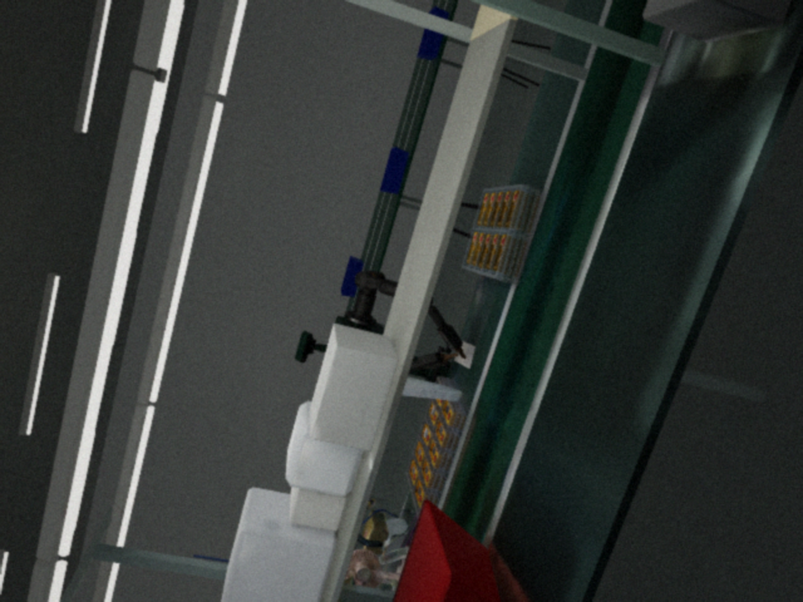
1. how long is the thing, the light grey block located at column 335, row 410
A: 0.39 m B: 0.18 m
A
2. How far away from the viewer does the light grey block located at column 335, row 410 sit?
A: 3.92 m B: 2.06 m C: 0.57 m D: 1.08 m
B
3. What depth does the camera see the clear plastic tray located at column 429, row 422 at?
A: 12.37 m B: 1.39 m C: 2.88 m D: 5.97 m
C
